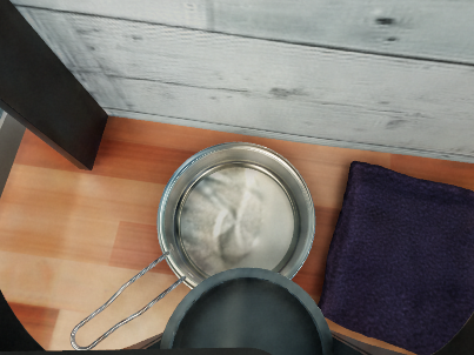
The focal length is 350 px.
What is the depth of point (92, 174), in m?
0.252
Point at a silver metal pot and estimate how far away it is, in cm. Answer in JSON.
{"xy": [253, 214], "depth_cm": 24.5}
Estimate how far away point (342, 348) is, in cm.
11.6
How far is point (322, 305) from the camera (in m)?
0.219
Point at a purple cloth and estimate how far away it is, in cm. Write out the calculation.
Location: (404, 290)
Edges: (388, 342), (430, 179)
Apparent size = √((430 - 388)² + (342 - 179)²) = 168 px
Physical size ≈ 11.2 cm
Distance from the camera = focal length · physical size / apparent size = 350 · 11.2 / 168 = 23.3 cm
